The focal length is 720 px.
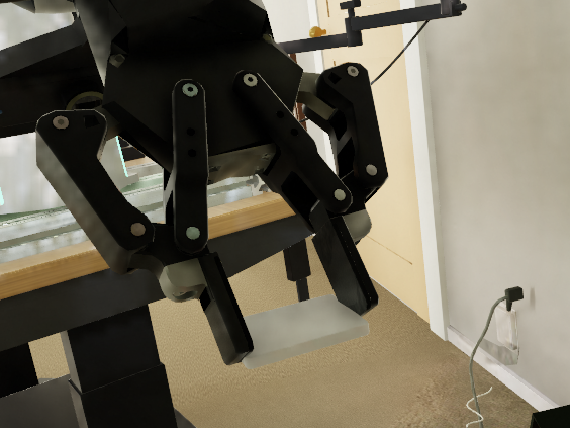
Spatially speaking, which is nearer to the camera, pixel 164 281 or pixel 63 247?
pixel 164 281

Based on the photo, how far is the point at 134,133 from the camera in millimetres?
273

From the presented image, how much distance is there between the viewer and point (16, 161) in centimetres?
81.9

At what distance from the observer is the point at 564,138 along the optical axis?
138.9 cm

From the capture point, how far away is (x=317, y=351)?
2.190 meters

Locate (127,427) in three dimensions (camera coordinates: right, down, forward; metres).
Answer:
(-0.183, 0.249, 0.840)

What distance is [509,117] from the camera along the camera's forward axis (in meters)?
1.576

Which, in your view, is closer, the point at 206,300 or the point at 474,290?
the point at 206,300

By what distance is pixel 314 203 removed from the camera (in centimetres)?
29.4

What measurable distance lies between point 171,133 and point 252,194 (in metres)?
0.651

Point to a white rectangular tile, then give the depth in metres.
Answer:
[303, 322], 0.273 metres

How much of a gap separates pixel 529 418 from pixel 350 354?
627 mm

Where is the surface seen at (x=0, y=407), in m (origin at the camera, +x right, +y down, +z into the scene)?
(-0.610, 0.415, 1.562)

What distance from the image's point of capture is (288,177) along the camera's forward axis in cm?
29.2

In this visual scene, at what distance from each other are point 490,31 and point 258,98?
1.441m

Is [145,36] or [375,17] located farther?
[375,17]

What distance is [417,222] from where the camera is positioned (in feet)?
7.149

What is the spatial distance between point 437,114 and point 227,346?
5.825ft
